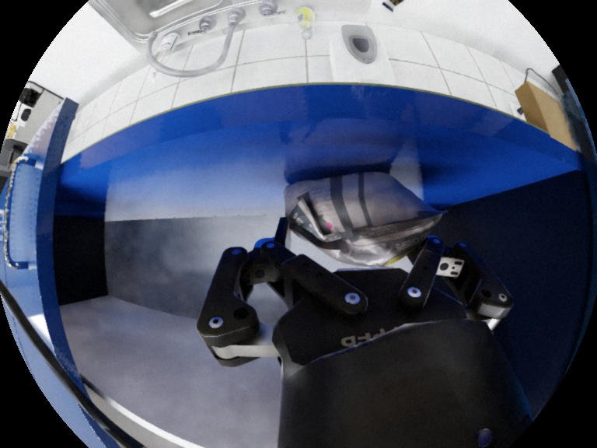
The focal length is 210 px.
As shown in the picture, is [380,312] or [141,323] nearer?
[380,312]

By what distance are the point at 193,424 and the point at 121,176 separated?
238 millimetres

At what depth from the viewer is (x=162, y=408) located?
0.435 ft

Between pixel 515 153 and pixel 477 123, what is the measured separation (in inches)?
1.77

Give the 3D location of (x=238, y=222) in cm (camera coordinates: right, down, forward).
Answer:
(-12.3, -0.4, 41.9)

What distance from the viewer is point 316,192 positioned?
139mm

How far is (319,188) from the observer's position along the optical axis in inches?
5.51

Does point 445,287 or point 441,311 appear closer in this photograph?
point 441,311

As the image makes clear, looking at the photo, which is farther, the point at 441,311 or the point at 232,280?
the point at 232,280

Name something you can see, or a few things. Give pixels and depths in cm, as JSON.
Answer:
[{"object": "dispenser", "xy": [364, 43], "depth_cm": 32.3}, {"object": "yellow dish soap bottle", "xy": [301, 16], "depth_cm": 39.8}, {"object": "faucet spout", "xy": [147, 50], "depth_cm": 27.5}, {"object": "sachet", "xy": [326, 218], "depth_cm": 14.1}]

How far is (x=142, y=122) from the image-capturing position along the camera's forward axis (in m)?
0.085

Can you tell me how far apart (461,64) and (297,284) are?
82.7 cm

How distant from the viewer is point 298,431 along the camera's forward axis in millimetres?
30

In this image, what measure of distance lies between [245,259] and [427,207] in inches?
4.28

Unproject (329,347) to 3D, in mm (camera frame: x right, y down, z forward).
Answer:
(10, 40, 60)

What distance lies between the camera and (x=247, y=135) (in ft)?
0.284

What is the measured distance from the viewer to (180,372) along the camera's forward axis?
0.210 metres

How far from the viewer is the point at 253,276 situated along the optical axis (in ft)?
0.368
